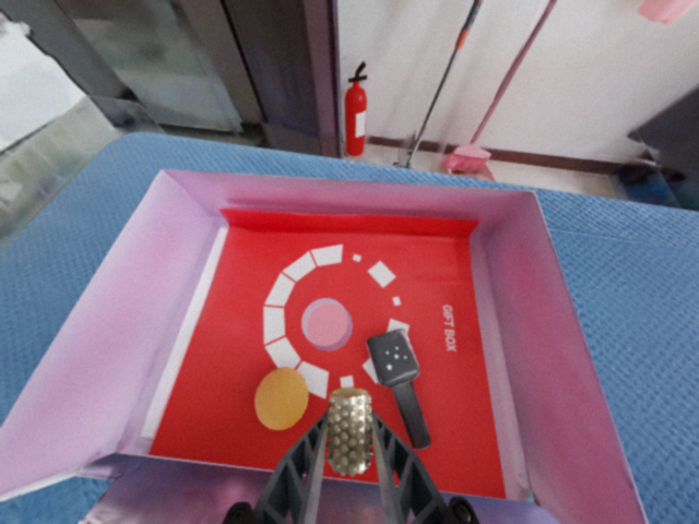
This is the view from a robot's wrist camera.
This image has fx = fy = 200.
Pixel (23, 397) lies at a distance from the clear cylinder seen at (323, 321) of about 0.17 meters.
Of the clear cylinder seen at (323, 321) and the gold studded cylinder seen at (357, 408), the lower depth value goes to the gold studded cylinder.
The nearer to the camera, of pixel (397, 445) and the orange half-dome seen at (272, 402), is pixel (397, 445).
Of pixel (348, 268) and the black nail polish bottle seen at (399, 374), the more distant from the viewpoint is pixel (348, 268).
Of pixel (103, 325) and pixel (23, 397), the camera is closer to pixel (23, 397).
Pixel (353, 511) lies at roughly 0.13 meters from the camera.
